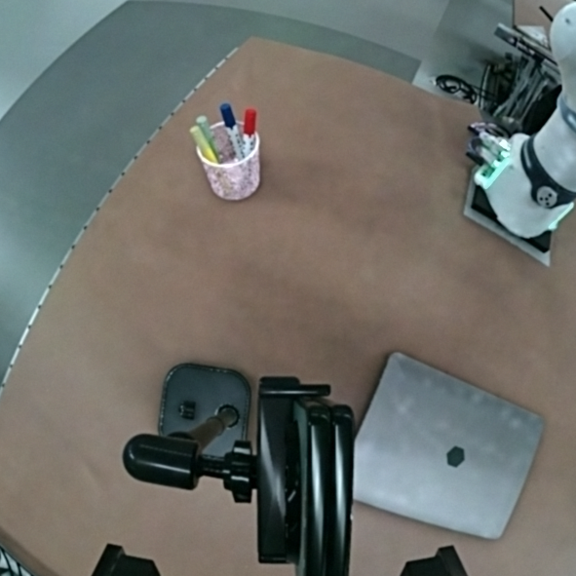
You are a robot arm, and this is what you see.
1. The black stand located at (x=212, y=443) vs the black phone located at (x=314, y=455), which is nearer the lens?
The black phone sits closer.
2. Can you tell if the pink pen holder located at (x=239, y=192) is closer to the camera than point (x=317, y=442)?
no
3. how far is the pink pen holder located at (x=239, y=192) from the grey laptop located at (x=433, y=441) in real life
approx 18.4 inches
4. camera to point (x=418, y=169) longer than camera to the grey laptop located at (x=433, y=441)?
yes
5. How far from point (x=477, y=445) is point (x=140, y=435)?
18.8 inches or so.
6. So how far away from us is point (x=66, y=536) in this picture?
About 14.9 inches.
7. At what distance from the camera does point (x=290, y=119) appear?
The camera is 23.5 inches from point (x=290, y=119).
8. What's the distance from my viewpoint to point (x=140, y=435)?
Around 5.4 inches.
